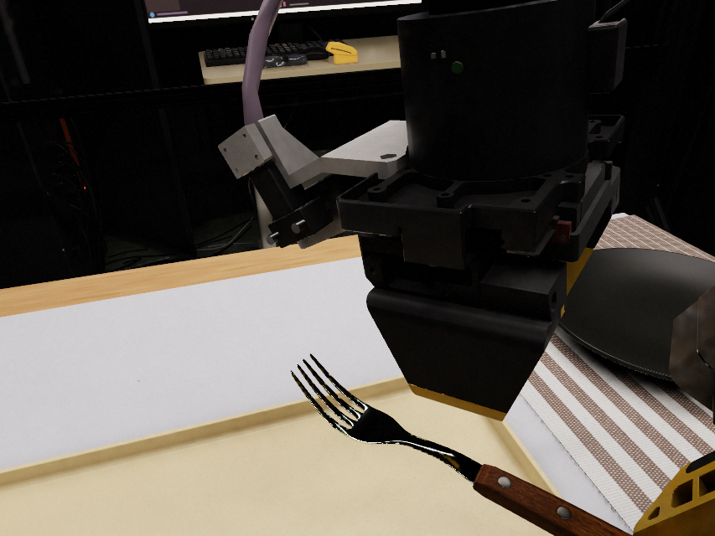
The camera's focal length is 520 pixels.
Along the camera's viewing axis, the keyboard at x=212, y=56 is 1546 mm out.
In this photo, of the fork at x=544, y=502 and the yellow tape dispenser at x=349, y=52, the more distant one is the yellow tape dispenser.
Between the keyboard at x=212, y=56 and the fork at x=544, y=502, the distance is 1588 mm.
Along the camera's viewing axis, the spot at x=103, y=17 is 1720 mm out.
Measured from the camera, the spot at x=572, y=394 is 404 mm away.
